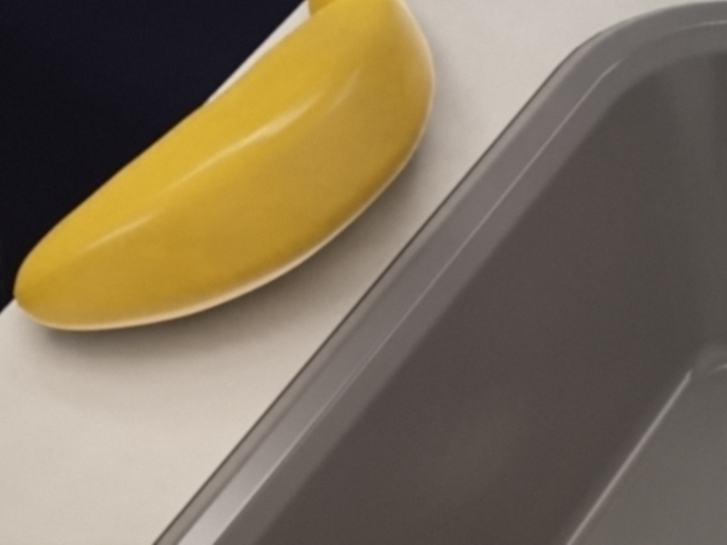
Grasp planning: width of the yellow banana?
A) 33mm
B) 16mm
A) 33mm

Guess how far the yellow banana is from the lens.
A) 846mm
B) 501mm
B) 501mm

